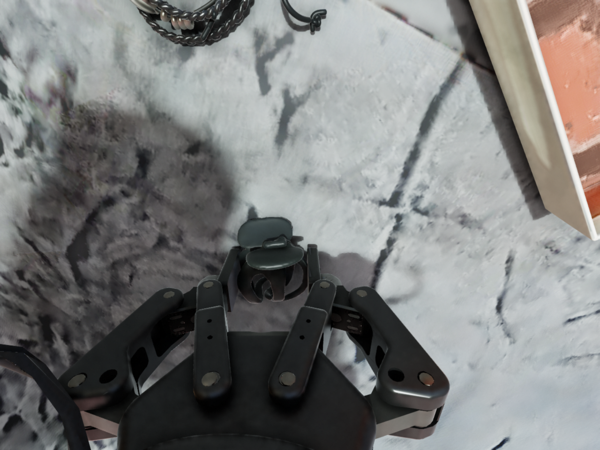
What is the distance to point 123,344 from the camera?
115mm

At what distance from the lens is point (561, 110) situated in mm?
146

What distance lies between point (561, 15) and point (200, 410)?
21.5 centimetres

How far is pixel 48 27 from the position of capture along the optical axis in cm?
14.1

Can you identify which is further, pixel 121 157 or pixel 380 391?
pixel 121 157

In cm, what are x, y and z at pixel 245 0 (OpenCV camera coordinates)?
(-2.4, -10.0, 12.9)

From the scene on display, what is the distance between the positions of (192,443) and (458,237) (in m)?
0.190

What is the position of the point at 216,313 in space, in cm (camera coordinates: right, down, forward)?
(-3.6, 3.8, 12.4)

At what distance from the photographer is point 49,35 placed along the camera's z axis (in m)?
0.143

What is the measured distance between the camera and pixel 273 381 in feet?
0.315

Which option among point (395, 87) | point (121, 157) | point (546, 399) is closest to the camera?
point (395, 87)

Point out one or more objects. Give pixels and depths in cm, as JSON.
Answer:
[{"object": "black braided bracelet", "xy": [189, 17], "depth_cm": 12.5}]

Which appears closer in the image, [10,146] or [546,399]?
[10,146]

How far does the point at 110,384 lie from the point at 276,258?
0.085 m

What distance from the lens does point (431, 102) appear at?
6.05 inches

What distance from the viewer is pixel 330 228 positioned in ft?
0.620

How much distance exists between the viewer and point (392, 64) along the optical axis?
0.145m

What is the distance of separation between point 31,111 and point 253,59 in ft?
0.429
